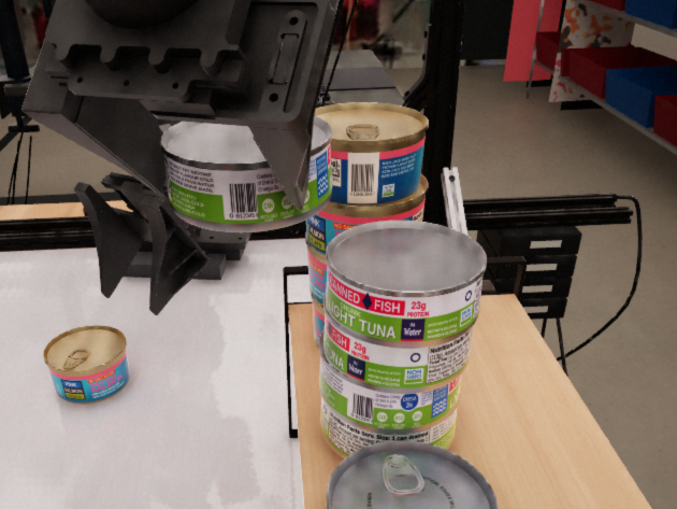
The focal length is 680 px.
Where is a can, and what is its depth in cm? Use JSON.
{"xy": [99, 386], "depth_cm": 69.2}
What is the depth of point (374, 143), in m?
0.406
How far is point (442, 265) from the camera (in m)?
0.359
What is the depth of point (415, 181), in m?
0.439
